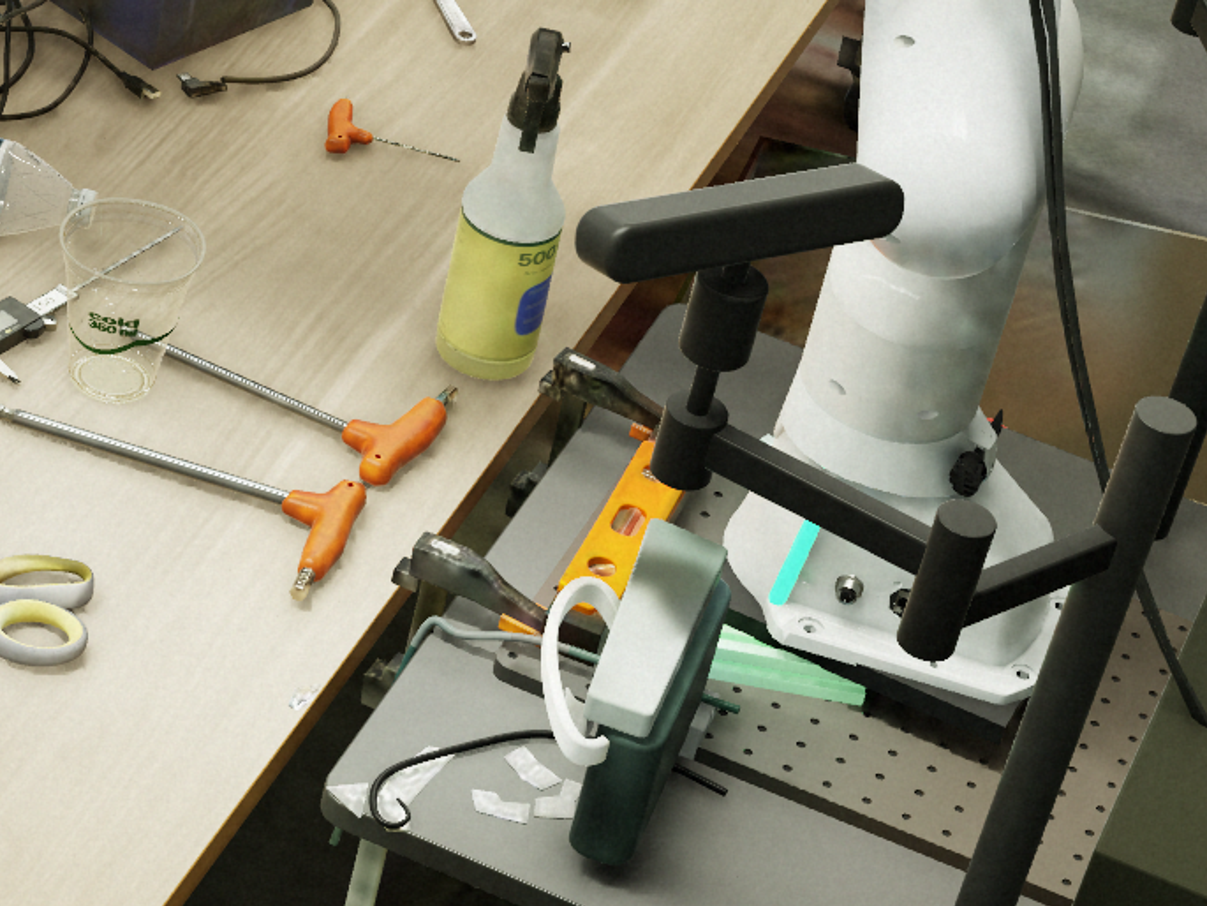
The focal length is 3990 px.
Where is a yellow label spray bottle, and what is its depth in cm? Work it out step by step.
Position in the image: (483, 274)
Edges: (454, 237), (555, 257)
Size in pixels = sqrt((555 - 454)**2 + (257 - 237)**2) = 103 px
Actual size ~ 6.8 cm
Depth = focal length * actual size / size in pixels = 3990 * 6.8 / 103 = 263.4 cm
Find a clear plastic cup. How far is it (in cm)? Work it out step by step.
Position in the image: (118, 321)
Edges: (75, 385), (148, 201)
Size in pixels = sqrt((148 - 75)**2 + (385 - 201)**2) = 198 px
Actual size ~ 12.8 cm
Depth = focal length * actual size / size in pixels = 3990 * 12.8 / 198 = 257.9 cm
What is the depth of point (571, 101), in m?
2.984
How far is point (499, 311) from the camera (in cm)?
265.3
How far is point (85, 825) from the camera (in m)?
2.287
